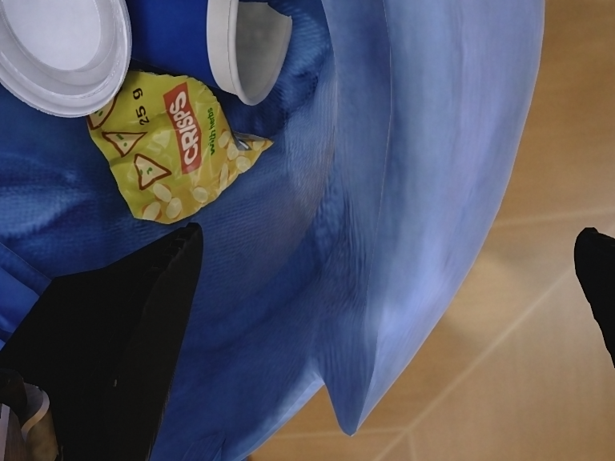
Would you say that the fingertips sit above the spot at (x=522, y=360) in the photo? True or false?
True.
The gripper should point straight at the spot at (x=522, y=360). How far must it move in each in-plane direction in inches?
Right: 4.2 inches and down: 7.6 inches.
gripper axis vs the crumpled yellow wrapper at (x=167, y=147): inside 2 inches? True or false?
False.
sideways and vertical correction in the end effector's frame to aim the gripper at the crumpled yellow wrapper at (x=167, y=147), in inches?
Left: 3.4 inches and down: 1.8 inches.
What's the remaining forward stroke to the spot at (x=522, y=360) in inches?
10.1 inches.
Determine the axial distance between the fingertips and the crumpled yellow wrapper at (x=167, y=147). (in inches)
7.9 inches.
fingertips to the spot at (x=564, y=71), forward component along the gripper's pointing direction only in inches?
9.8 inches.
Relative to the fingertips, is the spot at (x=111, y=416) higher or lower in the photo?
Lower.
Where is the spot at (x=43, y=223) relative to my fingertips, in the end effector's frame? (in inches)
Left: 5.5 inches, down: 2.9 inches and forward: 7.0 inches.
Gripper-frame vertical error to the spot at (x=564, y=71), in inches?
Down: 0.7 inches.
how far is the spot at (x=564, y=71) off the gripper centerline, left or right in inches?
Right: 4.2 inches.
